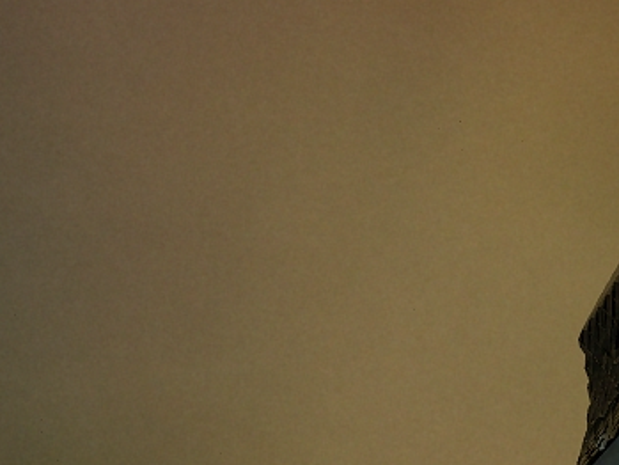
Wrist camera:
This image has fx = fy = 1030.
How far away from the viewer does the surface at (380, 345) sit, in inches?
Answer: The depth at the surface at (380, 345) is 13.7in.
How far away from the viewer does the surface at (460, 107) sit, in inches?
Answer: The depth at the surface at (460, 107) is 15.0in.
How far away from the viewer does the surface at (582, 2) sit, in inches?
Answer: The depth at the surface at (582, 2) is 16.1in.
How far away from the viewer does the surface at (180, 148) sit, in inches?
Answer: The depth at the surface at (180, 148) is 13.6in.
